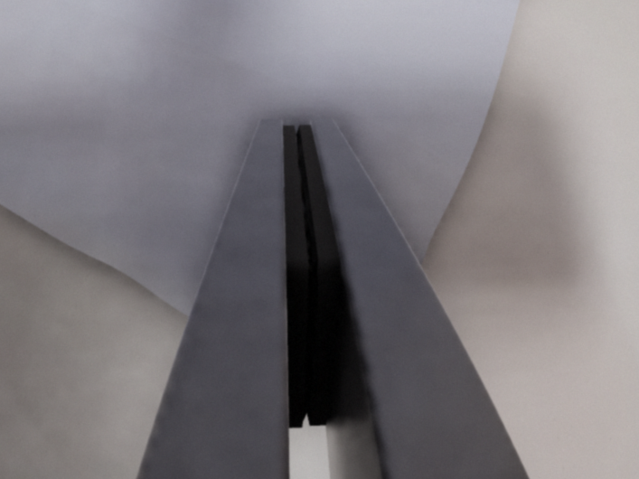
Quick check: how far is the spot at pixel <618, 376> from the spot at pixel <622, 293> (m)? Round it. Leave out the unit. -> 0.02
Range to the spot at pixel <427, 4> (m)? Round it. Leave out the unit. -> 0.10
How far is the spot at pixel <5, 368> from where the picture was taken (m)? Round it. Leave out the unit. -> 0.08
